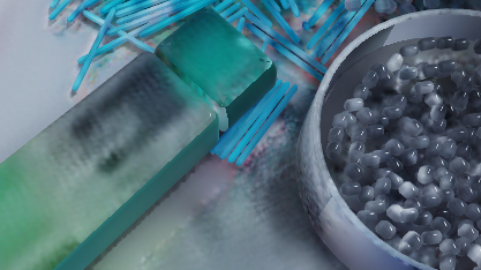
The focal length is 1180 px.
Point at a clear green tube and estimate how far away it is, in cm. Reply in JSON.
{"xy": [120, 166], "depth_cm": 18.8}
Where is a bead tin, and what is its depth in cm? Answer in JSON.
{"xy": [331, 214], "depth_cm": 18.5}
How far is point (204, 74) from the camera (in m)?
0.20
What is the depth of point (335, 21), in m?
0.22
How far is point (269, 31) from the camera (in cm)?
21.5
